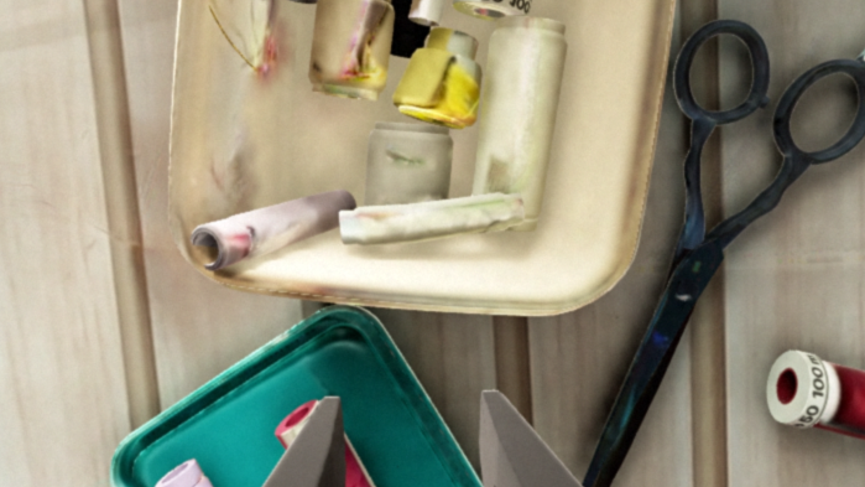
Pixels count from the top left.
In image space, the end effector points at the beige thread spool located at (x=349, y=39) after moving up.
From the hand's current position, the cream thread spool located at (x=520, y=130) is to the right.
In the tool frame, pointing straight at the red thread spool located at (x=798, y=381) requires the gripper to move down.
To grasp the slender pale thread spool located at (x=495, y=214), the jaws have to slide right.
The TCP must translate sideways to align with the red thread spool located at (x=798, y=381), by 0.108 m to the right.
